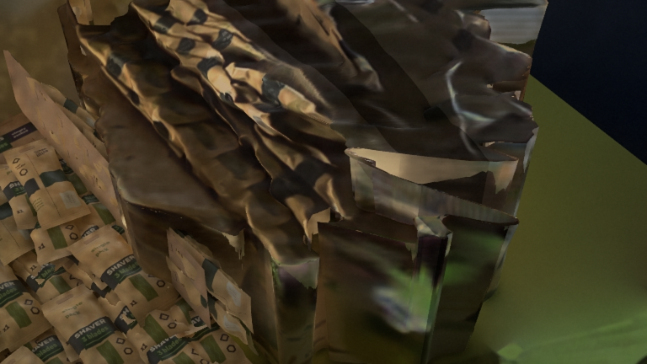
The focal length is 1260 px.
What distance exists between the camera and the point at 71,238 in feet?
5.228

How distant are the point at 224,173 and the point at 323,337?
28.5 centimetres

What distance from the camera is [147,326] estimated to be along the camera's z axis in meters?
1.508

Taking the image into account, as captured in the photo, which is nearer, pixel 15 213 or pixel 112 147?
pixel 112 147

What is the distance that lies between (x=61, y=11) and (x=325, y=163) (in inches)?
20.45

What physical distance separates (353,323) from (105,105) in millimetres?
415

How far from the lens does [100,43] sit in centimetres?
162.2

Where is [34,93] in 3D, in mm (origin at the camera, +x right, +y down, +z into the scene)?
(-379, -116, 1649)

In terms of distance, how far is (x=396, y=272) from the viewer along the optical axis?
147.9 centimetres

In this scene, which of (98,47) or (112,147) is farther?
(98,47)

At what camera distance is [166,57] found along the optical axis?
5.307ft

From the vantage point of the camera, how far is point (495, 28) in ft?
5.304

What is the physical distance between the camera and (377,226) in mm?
1428

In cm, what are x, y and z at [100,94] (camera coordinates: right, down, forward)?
(-28.3, -11.1, 160.0)

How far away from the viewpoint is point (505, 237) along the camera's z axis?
146.2 centimetres

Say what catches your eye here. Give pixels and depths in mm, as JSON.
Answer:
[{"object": "heaped sachet", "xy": [54, 191], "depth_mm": 1627}]

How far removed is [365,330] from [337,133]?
275mm
